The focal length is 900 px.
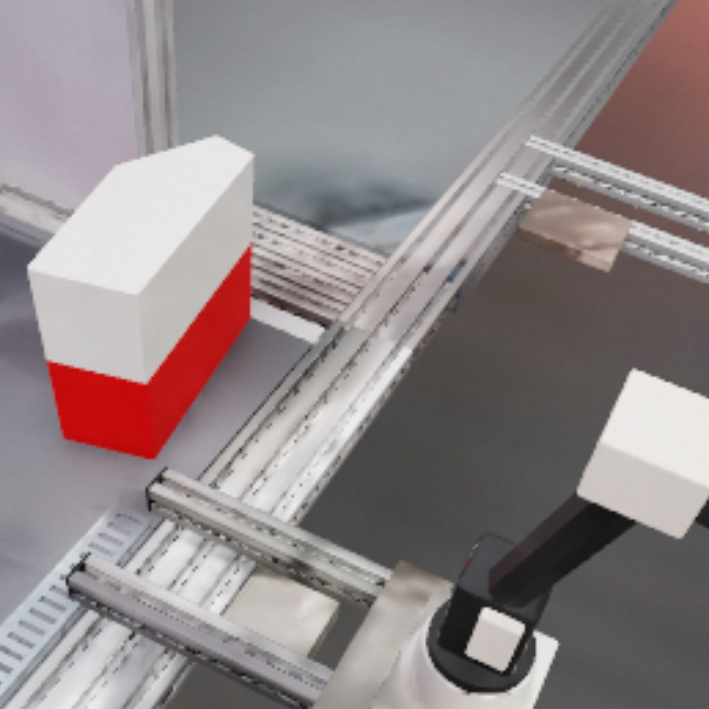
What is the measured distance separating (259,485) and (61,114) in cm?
45.5

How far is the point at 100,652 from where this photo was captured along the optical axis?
64.7cm

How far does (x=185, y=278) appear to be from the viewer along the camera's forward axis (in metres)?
0.765

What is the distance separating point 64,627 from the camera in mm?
658

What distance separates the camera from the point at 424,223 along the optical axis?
3.748 ft

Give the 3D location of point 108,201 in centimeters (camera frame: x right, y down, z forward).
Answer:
(-19.5, -11.2, 76.9)

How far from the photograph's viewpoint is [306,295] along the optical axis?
100.6 centimetres

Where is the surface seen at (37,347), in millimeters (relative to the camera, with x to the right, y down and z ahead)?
(-303, 2, 892)

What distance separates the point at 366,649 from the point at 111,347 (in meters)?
0.307

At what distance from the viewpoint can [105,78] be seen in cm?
95.1

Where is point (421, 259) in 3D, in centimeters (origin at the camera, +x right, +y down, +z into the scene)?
(7.9, -9.9, 108.5)

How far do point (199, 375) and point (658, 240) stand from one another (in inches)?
25.26

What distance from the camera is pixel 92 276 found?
694 millimetres

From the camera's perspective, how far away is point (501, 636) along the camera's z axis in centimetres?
51.7

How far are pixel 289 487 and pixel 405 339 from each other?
0.252 metres

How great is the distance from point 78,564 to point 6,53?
0.565m

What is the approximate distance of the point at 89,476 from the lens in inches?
30.51
